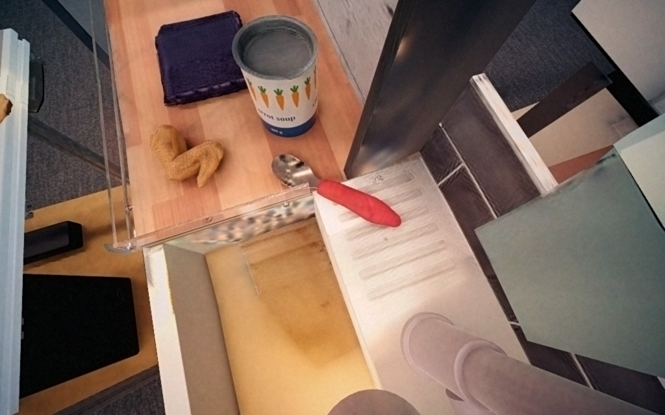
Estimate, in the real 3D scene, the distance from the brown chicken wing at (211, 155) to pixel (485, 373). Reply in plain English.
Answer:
Looks like 0.249 meters.
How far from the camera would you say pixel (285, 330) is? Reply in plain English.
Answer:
I'd say 0.291 meters.
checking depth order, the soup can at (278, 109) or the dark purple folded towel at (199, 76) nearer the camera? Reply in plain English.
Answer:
Looks like the soup can.
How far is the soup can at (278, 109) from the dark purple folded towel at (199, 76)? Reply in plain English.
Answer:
Roughly 0.112 meters.
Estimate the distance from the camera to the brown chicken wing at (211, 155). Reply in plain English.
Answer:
About 0.227 meters.
